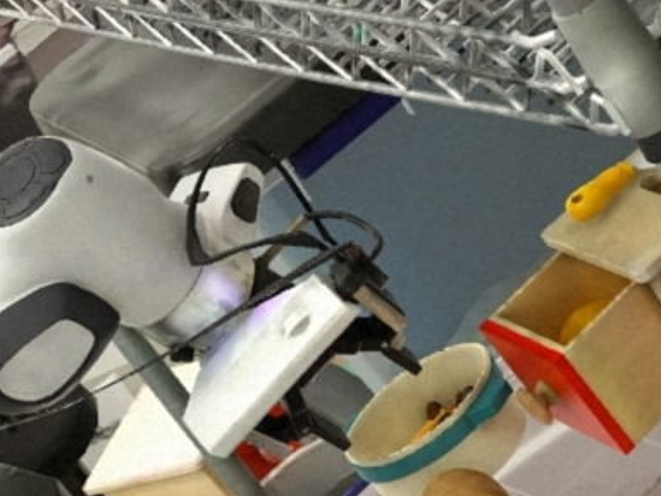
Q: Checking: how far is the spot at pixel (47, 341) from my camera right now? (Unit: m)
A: Roughly 1.96 metres
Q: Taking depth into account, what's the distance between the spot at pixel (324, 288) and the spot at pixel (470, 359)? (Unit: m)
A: Roughly 0.29 metres
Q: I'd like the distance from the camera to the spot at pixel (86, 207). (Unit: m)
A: Roughly 1.93 metres
